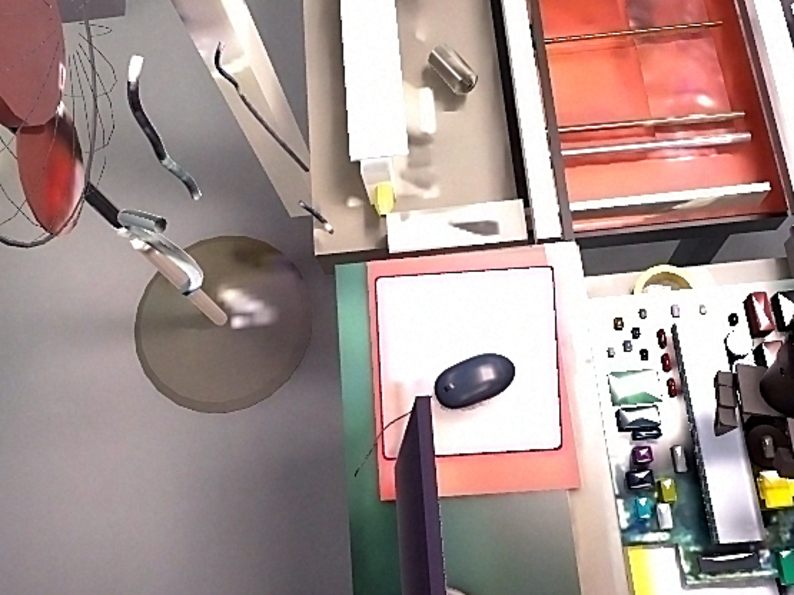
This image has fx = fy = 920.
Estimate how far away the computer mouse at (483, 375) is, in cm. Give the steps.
Actual span ≈ 11.6 cm
Opposite edges: (435, 395), (513, 364)
Apparent span = √((513 - 435)² + (395 - 364)²) = 84 px
Depth = focal length · actual span / apparent span = 920 · 11.6 / 84 = 127.0 cm
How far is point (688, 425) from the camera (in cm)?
123.2
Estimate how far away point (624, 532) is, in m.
1.19
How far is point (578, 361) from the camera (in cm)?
127.3
